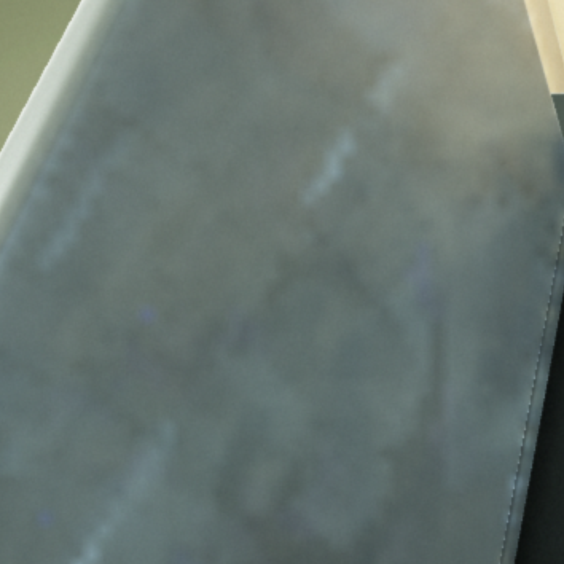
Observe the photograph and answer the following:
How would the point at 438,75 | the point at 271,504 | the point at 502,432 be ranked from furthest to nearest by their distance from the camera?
the point at 502,432, the point at 438,75, the point at 271,504

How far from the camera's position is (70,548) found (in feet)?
0.437

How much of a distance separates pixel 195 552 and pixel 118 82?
7.2cm

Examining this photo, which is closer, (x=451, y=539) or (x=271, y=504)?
(x=271, y=504)

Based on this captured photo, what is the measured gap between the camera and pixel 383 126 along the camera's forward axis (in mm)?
214

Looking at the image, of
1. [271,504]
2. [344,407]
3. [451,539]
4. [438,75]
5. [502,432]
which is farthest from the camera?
[502,432]

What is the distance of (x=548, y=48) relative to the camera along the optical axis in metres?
1.302

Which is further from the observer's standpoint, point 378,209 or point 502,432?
point 502,432

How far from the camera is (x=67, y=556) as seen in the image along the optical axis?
0.133 m

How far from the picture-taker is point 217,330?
16.1cm

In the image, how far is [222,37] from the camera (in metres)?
0.157

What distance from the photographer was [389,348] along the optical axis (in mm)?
225

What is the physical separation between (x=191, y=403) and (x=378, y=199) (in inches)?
3.00

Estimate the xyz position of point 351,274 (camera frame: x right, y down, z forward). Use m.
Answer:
(0.014, -0.001, 0.205)

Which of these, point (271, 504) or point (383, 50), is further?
point (383, 50)

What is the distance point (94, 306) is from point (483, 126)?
0.553ft

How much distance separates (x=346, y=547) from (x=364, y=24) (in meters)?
0.105

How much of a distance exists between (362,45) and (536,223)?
146mm

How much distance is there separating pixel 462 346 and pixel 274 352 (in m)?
0.104

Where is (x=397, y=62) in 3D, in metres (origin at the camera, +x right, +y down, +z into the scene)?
(0.025, -0.047, 0.219)

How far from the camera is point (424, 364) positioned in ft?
0.803

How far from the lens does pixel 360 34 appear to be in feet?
0.662

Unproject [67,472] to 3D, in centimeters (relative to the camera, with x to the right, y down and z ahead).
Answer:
(-2.7, 2.4, 13.2)
